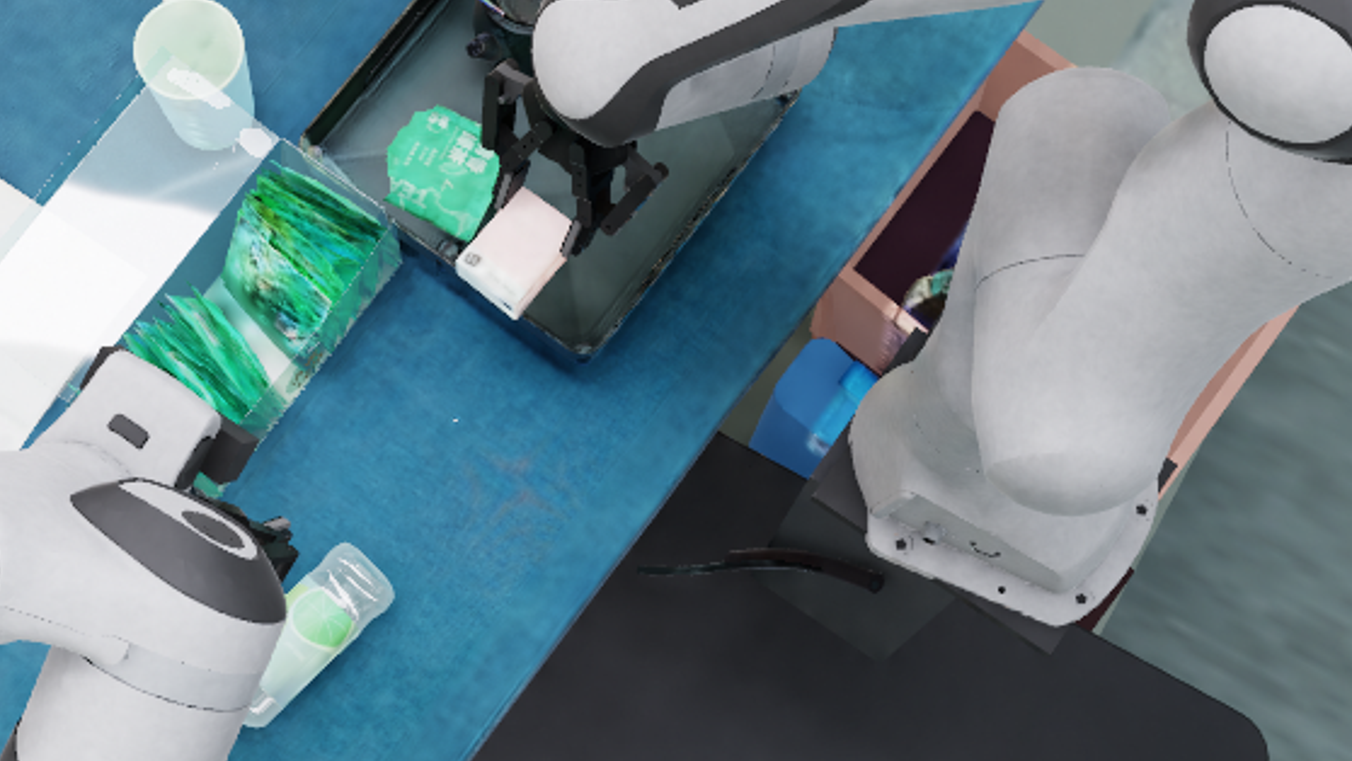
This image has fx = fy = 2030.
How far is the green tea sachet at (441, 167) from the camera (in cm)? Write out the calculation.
Actual size: about 8.5 cm
Opposite edges: (418, 217), (465, 119)
Apparent size = sqrt((465 - 418)^2 + (217 - 119)^2) = 109 px
Depth = focal length * actual size / apparent size = 2030 * 8.5 / 109 = 158.3 cm
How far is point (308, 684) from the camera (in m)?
1.47
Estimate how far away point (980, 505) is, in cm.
137.3
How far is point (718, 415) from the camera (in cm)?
149.2
